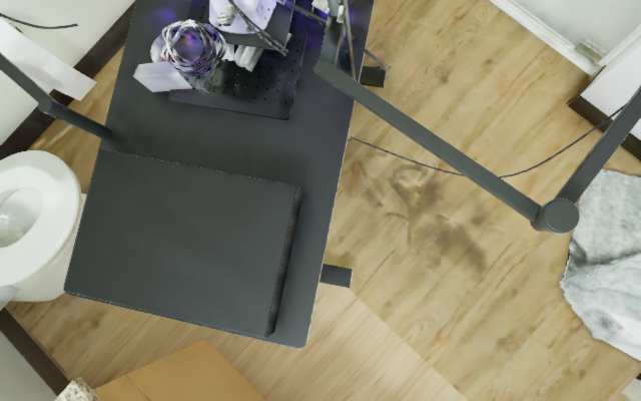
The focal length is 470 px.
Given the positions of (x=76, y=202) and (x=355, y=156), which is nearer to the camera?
(x=76, y=202)

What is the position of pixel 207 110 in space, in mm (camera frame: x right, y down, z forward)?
(-270, -215, 1124)

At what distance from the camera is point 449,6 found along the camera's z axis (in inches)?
73.11

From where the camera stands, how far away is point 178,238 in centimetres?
99.8

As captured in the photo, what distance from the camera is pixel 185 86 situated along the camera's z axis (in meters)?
1.112

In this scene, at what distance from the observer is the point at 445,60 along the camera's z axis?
183.1 cm

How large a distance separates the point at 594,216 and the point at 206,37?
1.457 meters

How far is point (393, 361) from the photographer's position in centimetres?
171.3

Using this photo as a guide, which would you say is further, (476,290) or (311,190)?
(476,290)

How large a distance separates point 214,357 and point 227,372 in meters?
0.069

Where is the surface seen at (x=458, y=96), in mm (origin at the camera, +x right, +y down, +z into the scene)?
(530, -399, 1807)

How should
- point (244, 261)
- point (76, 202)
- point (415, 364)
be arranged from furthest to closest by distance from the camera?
point (415, 364), point (76, 202), point (244, 261)

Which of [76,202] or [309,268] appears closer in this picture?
[309,268]

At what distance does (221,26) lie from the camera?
1.072 metres

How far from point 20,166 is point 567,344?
6.403 ft

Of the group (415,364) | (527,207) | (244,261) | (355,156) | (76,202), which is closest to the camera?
(527,207)

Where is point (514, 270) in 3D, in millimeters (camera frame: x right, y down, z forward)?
(703, 253, 1703)

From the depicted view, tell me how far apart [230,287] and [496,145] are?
1.225 m

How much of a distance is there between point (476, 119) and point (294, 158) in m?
0.984

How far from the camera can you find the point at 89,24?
1.802m

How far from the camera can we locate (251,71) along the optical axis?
43.67 inches

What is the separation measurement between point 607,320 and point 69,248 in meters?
1.892

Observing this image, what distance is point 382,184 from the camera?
70.84 inches
